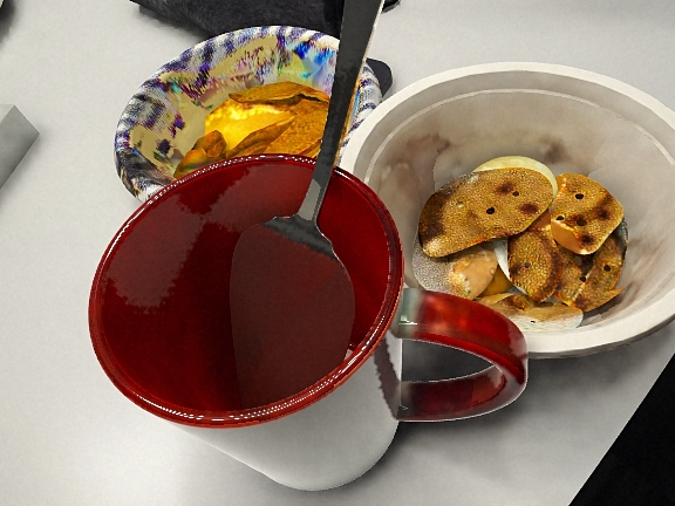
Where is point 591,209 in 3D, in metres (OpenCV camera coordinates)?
(0.118, -0.021, 0.250)

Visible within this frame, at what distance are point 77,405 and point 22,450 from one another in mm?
27

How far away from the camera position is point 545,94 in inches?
10.25

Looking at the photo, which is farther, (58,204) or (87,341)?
(58,204)

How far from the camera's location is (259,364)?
0.205 metres

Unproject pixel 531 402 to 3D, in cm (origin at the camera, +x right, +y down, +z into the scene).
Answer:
(8.2, 6.3, 22.9)

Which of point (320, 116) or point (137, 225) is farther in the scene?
point (320, 116)

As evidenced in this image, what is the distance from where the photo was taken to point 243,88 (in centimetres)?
35.9

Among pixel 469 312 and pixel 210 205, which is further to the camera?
pixel 210 205

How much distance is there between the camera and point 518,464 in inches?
8.49

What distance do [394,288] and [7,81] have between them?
399 millimetres

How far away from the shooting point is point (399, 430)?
9.11 inches

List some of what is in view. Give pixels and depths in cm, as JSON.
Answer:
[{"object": "brown snack", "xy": [484, 193], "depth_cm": 27.0}, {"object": "serving spatula", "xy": [292, 299], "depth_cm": 18.3}]

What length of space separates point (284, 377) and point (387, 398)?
0.042 m

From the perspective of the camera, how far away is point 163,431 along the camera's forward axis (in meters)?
0.248

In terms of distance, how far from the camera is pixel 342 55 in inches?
6.03

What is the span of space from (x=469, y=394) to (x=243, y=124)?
0.726 ft

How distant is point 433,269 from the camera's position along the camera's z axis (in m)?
0.263
